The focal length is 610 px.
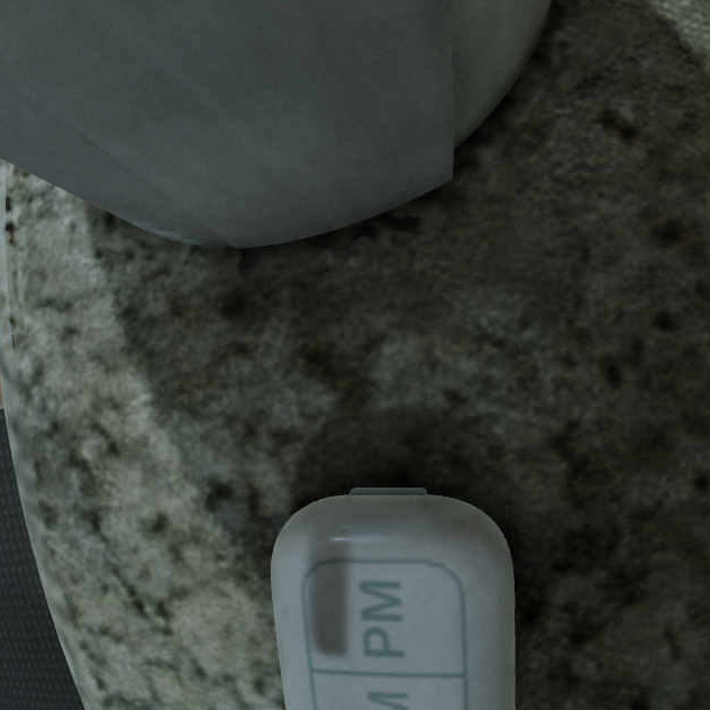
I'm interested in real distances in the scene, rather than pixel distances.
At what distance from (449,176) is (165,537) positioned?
0.321ft

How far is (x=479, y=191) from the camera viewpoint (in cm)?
11.8

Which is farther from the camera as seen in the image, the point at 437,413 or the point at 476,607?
the point at 437,413

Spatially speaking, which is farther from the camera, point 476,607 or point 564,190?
point 564,190

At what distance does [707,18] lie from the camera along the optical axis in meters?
0.109

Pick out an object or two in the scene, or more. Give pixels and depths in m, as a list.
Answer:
- white case (383, 574): 0.096 m

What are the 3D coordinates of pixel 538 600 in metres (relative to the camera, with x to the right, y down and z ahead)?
(0.035, 0.049, 0.111)

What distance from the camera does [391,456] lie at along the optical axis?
0.389 ft

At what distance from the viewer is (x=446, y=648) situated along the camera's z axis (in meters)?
0.093

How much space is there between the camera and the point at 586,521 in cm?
11.0

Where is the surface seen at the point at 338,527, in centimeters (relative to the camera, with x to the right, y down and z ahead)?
(-0.3, 2.9, 10.0)

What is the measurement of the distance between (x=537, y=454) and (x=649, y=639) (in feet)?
0.155

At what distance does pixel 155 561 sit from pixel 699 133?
0.152m

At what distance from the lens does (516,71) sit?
0.369ft

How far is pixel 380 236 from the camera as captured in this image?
122 millimetres

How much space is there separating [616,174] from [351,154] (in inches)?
2.24

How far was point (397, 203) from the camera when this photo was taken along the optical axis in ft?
0.388
